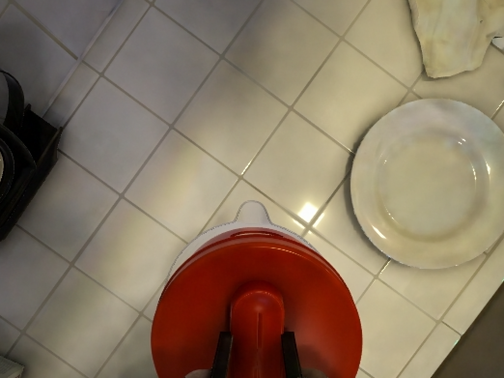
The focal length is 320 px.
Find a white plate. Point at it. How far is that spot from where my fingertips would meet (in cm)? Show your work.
Where the fingertips would meet: pixel (257, 347), depth ≈ 17.3 cm
White plate: pixel (420, 210), depth ≈ 41.9 cm
Ahead = object depth − fingertip depth = 41.9 − 17.3 = 24.6 cm
Right of the fingertips ≈ 20.7 cm
Down from the fingertips ≈ -9.0 cm
Straight-line distance = √(ahead² + right² + down²) = √(24.6² + 20.7² + (-9.0)²) = 33.4 cm
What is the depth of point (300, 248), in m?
0.18
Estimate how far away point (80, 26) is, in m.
0.39
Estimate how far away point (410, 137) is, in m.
0.41
